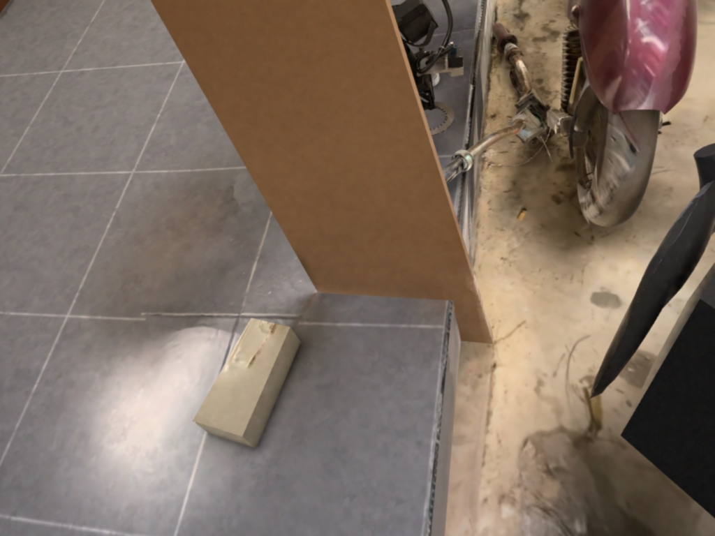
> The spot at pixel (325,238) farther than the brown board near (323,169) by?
159 millimetres.
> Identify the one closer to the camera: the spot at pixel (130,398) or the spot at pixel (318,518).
The spot at pixel (318,518).
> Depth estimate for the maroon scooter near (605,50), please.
1000 millimetres.
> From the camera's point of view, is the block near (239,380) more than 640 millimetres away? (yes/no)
Yes.
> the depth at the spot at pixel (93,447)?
1215 millimetres.
